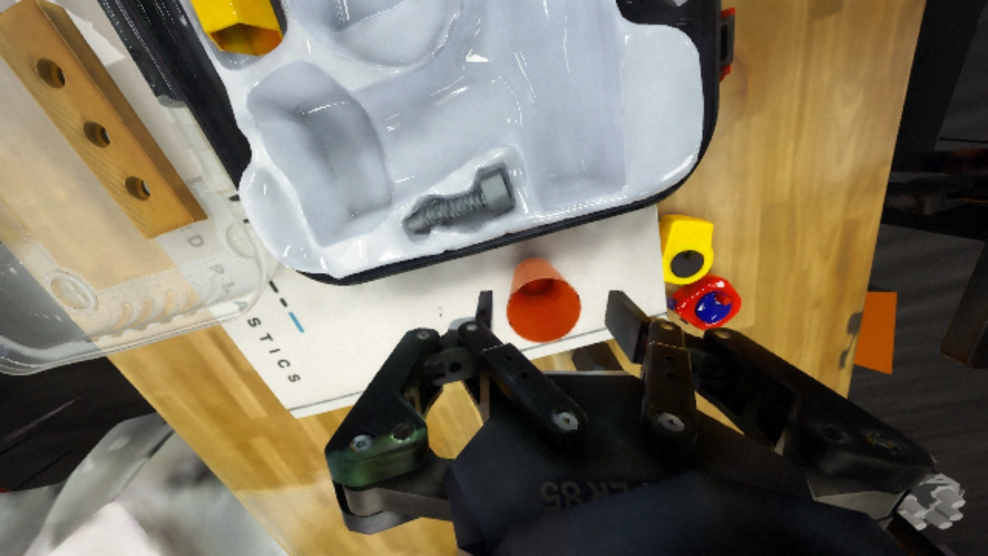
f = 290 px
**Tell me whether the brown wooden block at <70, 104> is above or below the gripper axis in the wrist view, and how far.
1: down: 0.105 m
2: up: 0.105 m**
2: up: 0.105 m

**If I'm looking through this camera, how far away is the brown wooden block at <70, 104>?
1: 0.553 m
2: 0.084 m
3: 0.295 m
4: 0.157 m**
4: 0.157 m

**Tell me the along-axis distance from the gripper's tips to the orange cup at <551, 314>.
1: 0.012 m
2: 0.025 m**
1: 0.012 m

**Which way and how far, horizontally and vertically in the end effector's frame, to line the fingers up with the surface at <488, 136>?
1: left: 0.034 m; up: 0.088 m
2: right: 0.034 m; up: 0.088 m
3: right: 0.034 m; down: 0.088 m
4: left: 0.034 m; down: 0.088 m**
1: left: 0.034 m; up: 0.088 m

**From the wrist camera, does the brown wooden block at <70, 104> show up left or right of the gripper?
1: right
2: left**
2: left

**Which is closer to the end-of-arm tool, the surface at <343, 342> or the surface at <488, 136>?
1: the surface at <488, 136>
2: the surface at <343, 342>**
1: the surface at <488, 136>

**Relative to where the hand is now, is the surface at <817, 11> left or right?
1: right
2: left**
1: right

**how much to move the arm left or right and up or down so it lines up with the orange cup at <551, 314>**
Right: 0.006 m; down: 0.014 m

